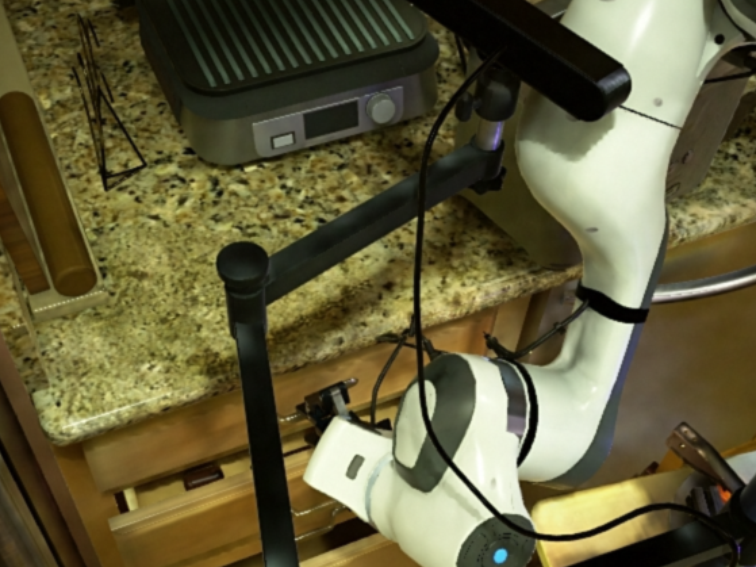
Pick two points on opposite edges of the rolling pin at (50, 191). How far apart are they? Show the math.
Real span ≈ 4.0 cm
Edges: (25, 200), (64, 187)
Apparent span = √((64 − 25)² + (200 − 187)²) = 41 px
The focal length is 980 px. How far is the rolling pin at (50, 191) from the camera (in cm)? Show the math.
Distance = focal length × real span ÷ apparent span = 980 × 4.0 ÷ 41 = 95.6 cm
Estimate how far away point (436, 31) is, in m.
1.240
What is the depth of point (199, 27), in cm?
108.0
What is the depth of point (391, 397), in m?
1.198
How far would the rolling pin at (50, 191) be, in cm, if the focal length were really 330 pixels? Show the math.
Distance = focal length × real span ÷ apparent span = 330 × 4.0 ÷ 41 = 32.2 cm
